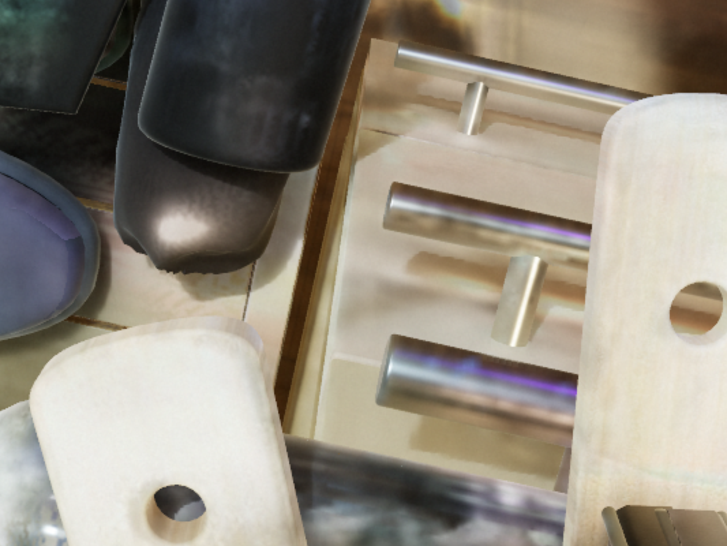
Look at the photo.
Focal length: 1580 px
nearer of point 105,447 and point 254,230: Point 105,447
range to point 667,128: 17.3 centimetres
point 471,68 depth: 66.4 centimetres
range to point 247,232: 53.1 centimetres
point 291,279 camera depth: 59.6 centimetres
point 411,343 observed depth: 25.3 centimetres
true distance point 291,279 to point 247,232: 6.8 centimetres
